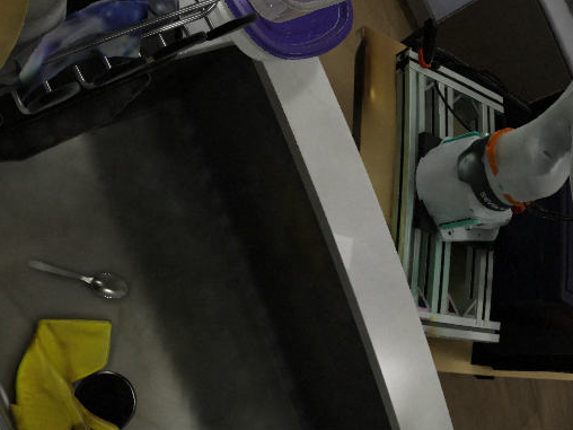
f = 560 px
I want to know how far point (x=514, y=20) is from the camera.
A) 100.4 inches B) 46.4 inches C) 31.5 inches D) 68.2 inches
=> D)
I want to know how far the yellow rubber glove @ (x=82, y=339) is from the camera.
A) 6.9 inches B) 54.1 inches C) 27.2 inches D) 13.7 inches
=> C)
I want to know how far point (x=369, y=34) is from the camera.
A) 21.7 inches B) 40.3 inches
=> B)
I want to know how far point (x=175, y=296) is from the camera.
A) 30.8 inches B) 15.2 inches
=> A)
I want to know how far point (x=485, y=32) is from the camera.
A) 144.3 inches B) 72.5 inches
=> B)
